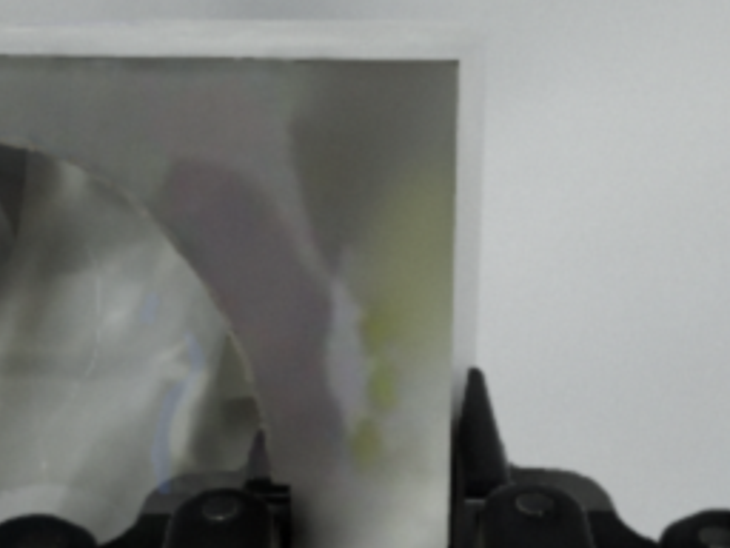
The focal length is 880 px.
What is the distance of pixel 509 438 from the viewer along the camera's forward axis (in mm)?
382

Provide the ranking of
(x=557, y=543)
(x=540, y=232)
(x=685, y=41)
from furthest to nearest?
(x=540, y=232)
(x=685, y=41)
(x=557, y=543)

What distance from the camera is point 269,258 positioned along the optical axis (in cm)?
10.1

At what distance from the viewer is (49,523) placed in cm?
9.8

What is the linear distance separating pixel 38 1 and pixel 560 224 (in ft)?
0.732

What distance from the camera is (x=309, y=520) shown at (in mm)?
111

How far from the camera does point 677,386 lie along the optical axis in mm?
366

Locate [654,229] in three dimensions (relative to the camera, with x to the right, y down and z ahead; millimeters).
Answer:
(114, -17, 345)

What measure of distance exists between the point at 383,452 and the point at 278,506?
1.5 cm

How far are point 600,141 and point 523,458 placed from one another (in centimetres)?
14.2

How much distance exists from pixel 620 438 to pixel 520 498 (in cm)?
29.3

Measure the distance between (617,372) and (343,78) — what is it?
0.299 m

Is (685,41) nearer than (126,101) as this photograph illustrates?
No

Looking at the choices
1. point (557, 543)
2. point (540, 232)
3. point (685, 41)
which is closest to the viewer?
point (557, 543)

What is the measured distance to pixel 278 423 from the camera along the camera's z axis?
107 mm

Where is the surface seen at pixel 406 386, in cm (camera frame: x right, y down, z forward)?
(0.5, 1.3, 10.5)

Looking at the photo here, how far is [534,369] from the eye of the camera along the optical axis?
1.215ft

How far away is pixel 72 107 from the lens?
99 mm

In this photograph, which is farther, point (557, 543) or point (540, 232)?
point (540, 232)

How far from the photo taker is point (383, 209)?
98mm

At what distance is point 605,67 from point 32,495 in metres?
0.271

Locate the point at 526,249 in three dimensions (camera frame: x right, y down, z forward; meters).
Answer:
(0.065, -0.010, 0.354)
